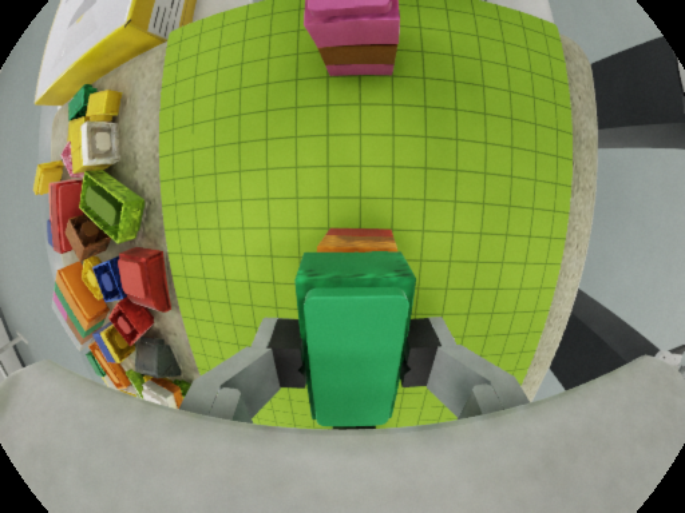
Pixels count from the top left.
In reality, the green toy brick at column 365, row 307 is 30 millimetres wide.
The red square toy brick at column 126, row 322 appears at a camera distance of 162 millimetres.
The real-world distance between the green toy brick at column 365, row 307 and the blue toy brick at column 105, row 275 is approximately 211 millimetres.
